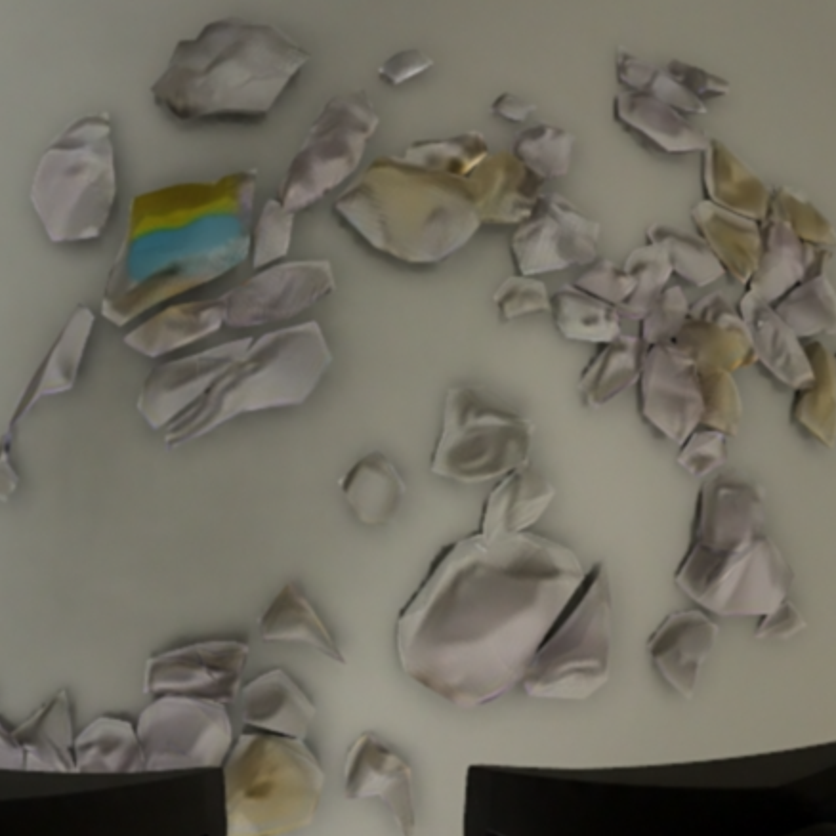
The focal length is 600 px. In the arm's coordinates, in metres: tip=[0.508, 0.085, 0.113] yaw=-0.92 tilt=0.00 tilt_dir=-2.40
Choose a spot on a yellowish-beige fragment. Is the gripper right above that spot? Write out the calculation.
Yellowish-beige fragment: pixel (275, 791)
Going straight down, the gripper lands at: (340, 679)
Offset right in the image ≈ -0.018 m
Offset up in the image ≈ -0.032 m
Image right, in the arm's axes = (cos(yaw), sin(yaw)) = (cos(-0.92), sin(-0.92)) = (0.606, -0.796)
Image up, in the arm's axes = (-sin(yaw), cos(yaw)) = (0.796, 0.606)
Move = offset right × image right + offset up × image up = -0.018 × (0.606, -0.796) + (-0.032) × (0.796, 0.606) = (-0.036, -0.005) m
New position = tip + move = (0.508, 0.085) + (-0.036, -0.005) = (0.472, 0.080) m
Distance to move = √((-0.036)² + (-0.005)²) = 0.036 m
Lined up (within 0.02 m)? 0.036 ≥ 0.02, so no
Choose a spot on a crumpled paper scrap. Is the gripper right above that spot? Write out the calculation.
Crumpled paper scrap: pixel (459, 651)
Going straight down, the gripper lands at: (340, 679)
Offset right in the image ≈ 0.033 m
Offset up in the image ≈ 0.011 m
Image right, in the arm's axes = (cos(yaw), sin(yaw)) = (cos(-0.92), sin(-0.92)) = (0.606, -0.796)
Image up, in the arm's axes = (-sin(yaw), cos(yaw)) = (0.796, 0.606)
Move = offset right × image right + offset up × image up = 0.033 × (0.606, -0.796) + 0.011 × (0.796, 0.606) = (0.029, -0.020) m
New position = tip + move = (0.508, 0.085) + (0.029, -0.020) = (0.537, 0.065) m
Distance to move = √(0.029² + (-0.020)²) = 0.035 m
Lined up (within 0.02 m)? 0.035 ≥ 0.02, so no
